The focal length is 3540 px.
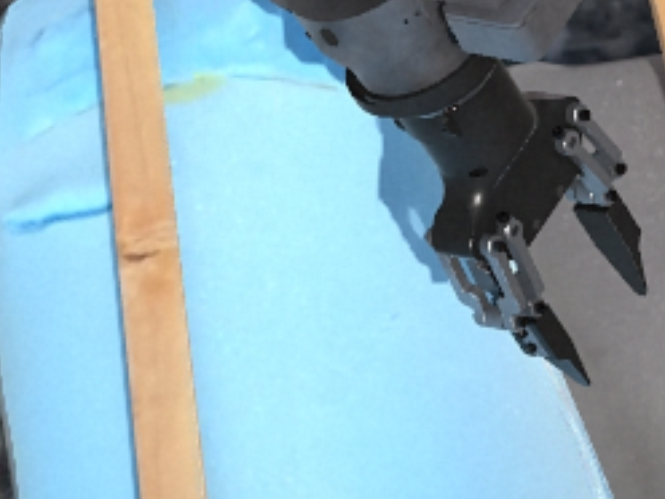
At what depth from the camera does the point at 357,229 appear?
169.6 cm

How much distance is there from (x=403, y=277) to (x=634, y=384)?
0.743ft

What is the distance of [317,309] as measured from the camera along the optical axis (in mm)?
1659

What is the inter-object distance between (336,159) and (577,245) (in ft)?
0.697

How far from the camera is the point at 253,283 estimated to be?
5.449 feet

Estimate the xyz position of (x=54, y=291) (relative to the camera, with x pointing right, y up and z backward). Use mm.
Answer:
(-132, -20, -1693)

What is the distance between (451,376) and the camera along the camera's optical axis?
1.673 meters

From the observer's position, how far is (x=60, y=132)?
1743 millimetres

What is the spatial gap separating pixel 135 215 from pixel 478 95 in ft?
0.729

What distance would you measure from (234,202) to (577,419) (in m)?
0.254

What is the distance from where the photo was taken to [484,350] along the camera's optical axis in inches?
67.39

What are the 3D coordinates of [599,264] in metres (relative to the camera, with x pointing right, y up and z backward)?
(0.142, -0.008, -1.878)

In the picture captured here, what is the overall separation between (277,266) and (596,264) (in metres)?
0.267

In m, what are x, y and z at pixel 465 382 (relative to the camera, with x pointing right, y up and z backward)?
(0.063, -0.063, -1.680)

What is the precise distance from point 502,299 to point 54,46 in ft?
1.091

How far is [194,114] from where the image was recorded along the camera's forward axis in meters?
1.721

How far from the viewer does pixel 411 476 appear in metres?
1.619

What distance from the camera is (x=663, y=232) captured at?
1884 mm
